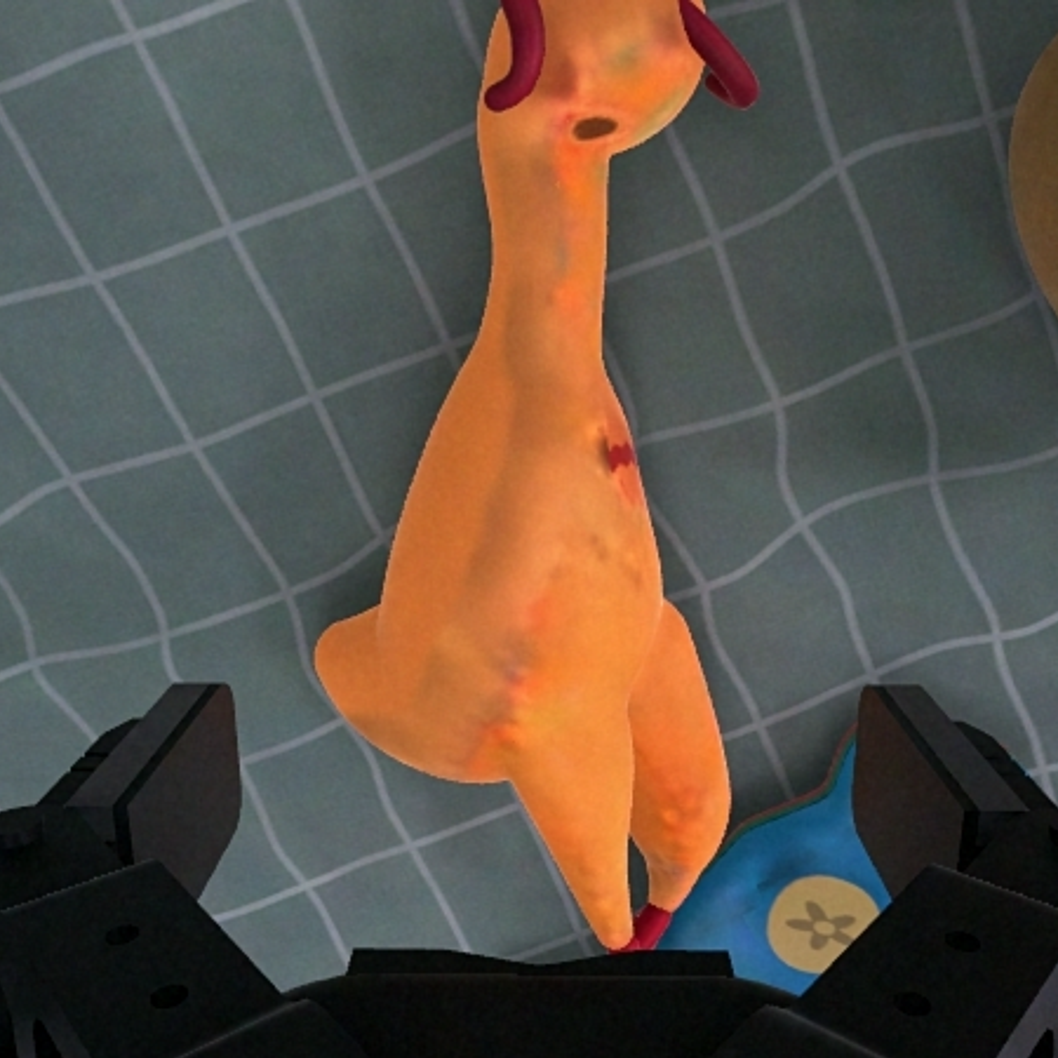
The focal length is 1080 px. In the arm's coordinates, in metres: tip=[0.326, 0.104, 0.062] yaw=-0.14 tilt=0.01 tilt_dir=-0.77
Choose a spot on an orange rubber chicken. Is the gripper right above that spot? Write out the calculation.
Orange rubber chicken: at (523, 652)
Where the gripper would land: (544, 541)
Gap right in the picture ≈ -0.005 m
Gap up in the picture ≈ -0.026 m
Picture right, in the arm's axes = (cos(yaw), sin(yaw)) = (cos(-0.14), sin(-0.14)) = (0.990, -0.140)
Picture up, in the arm's axes = (-sin(yaw), cos(yaw)) = (0.140, 0.990)
Move = gap right · picture right + gap up · picture up = -0.005 · (0.990, -0.140) + (-0.026) · (0.140, 0.990) = (-0.009, -0.025) m
Target = tip + move = (0.326, 0.104) + (-0.009, -0.025) = (0.317, 0.079) m
Distance to move = √((-0.009)² + (-0.025)²) = 0.027 m
Lined up (within 0.02 m)? 0.027 ≥ 0.02, so no
